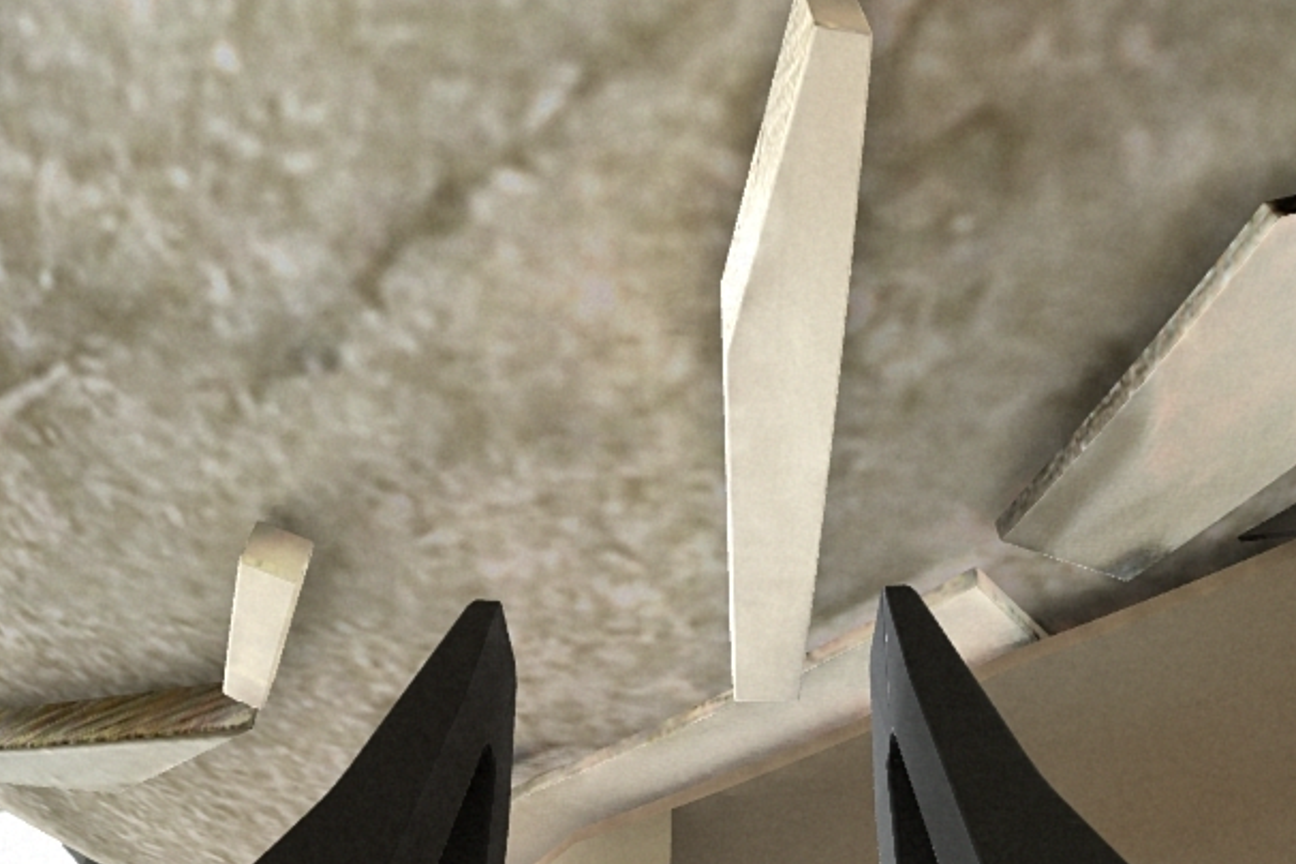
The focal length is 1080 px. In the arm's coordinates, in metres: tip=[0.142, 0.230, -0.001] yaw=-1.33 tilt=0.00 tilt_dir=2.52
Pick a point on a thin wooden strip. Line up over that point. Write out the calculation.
Thin wooden strip: pixel (792, 407)
Where the gripper would land: (696, 358)
Error right in the image ≈ 0.013 m
Error up in the image ≈ 0.006 m (as if seen from straight overhead; perspective puts the point's pixel below the landing spot)
Image right, in the arm's axes = (cos(yaw), sin(yaw)) = (cos(-1.33), sin(-1.33)) = (0.238, -0.971)
Image up, in the arm's axes = (-sin(yaw), cos(yaw)) = (0.971, 0.238)
Move = error right · image right + error up · image up = 0.013 · (0.238, -0.971) + 0.006 · (0.971, 0.238) = (0.009, -0.011) m
Target = tip + move = (0.142, 0.230) + (0.009, -0.011) = (0.151, 0.219) m
Length of the move = √(0.009² + (-0.011)²) = 0.014 m
Lined up to begin with (within 0.02 m)? 0.014 < 0.02, so yes
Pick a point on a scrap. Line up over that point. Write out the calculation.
Scrap: pixel (259, 646)
Where the gripper would land: (696, 358)
Error right in the image ≈ -0.079 m
Error up in the image ≈ -0.059 m
Image right, in the arm's axes = (cos(yaw), sin(yaw)) = (cos(-1.33), sin(-1.33)) = (0.238, -0.971)
Image up, in the arm's axes = (-sin(yaw), cos(yaw)) = (0.971, 0.238)
Move = error right · image right + error up · image up = -0.079 · (0.238, -0.971) + (-0.059) · (0.971, 0.238) = (-0.076, 0.063) m
Target = tip + move = (0.142, 0.230) + (-0.076, 0.063) = (0.066, 0.293) m
Length of the move = √((-0.076)² + 0.063²) = 0.099 m
Lined up to begin with (within 0.02 m)? 0.099 ≥ 0.02, so no
